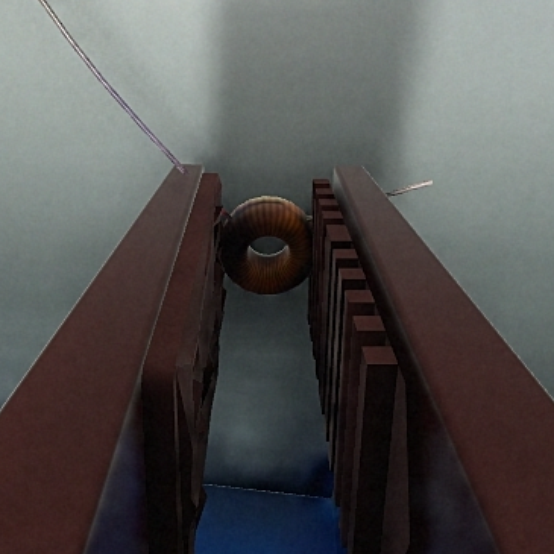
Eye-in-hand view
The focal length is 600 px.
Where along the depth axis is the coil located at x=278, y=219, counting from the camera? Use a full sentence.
The photo places the coil located at x=278, y=219 at a depth of 7.2 centimetres.

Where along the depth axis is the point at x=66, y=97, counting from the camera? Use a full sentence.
The photo places the point at x=66, y=97 at a depth of 8.3 centimetres.

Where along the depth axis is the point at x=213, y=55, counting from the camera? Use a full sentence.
The photo places the point at x=213, y=55 at a depth of 8.0 centimetres.

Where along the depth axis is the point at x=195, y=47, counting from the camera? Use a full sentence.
The photo places the point at x=195, y=47 at a depth of 8.0 centimetres.

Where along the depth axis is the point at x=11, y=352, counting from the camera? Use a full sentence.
The photo places the point at x=11, y=352 at a depth of 10.9 centimetres.

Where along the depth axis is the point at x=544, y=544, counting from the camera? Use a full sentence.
The photo places the point at x=544, y=544 at a depth of 2.6 centimetres.

